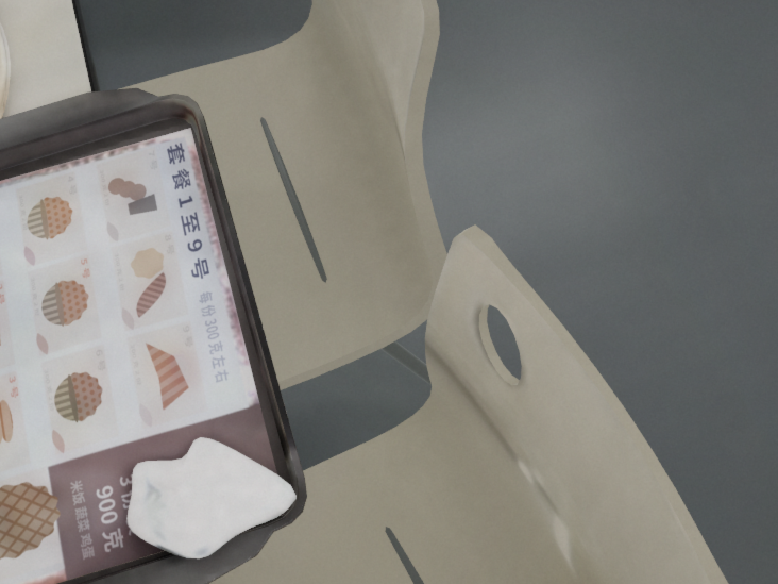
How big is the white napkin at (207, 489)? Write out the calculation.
Actual size ≈ 10.5 cm
Endpoints: (132, 532), (256, 462)
Size in the image = √((256 − 132)² + (532 − 462)²) = 142 px
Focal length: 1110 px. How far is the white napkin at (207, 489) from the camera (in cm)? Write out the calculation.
Distance = focal length × actual size / size in the image = 1110 × 10.5 / 142 = 82.1 cm
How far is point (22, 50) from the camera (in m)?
1.00
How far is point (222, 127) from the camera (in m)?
1.33
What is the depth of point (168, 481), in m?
0.81
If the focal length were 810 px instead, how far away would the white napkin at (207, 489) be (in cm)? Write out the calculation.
Distance = focal length × actual size / size in the image = 810 × 10.5 / 142 = 59.9 cm
